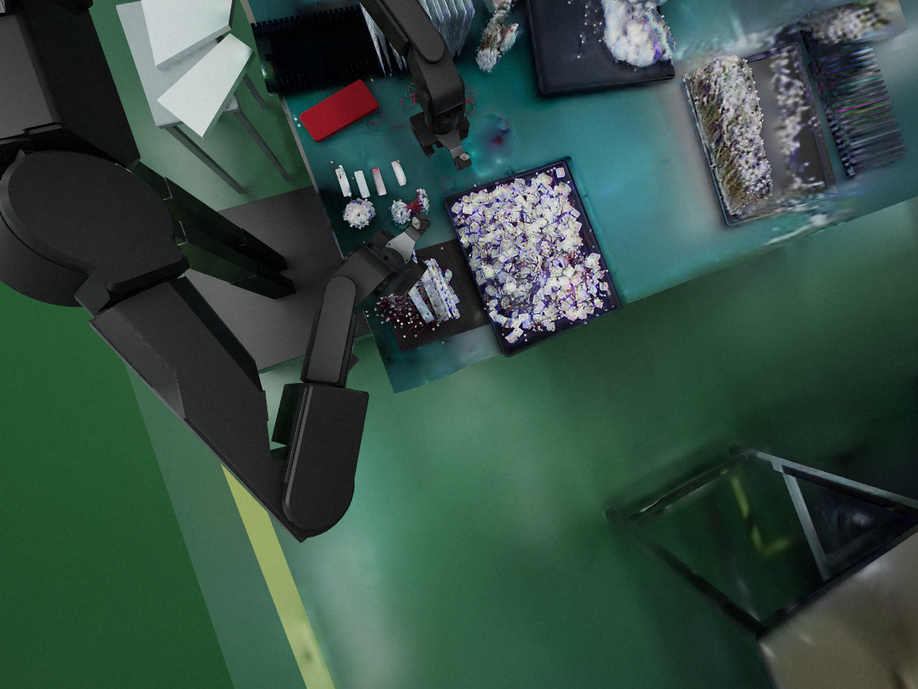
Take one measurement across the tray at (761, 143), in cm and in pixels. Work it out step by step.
Real size: about 42.1 cm
Edge pixels: (739, 57), (782, 211)
Size in the image = sqrt((782 - 739)^2 + (211 - 57)^2) = 160 px
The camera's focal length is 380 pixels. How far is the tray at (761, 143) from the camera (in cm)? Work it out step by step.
Depth = focal length * real size / size in the image = 380 * 42.1 / 160 = 100.0 cm
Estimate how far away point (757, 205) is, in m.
1.038
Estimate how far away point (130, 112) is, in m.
1.612
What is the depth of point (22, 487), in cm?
149.0
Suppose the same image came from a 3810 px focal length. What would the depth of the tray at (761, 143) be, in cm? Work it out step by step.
Depth = focal length * real size / size in the image = 3810 * 42.1 / 160 = 1002.5 cm
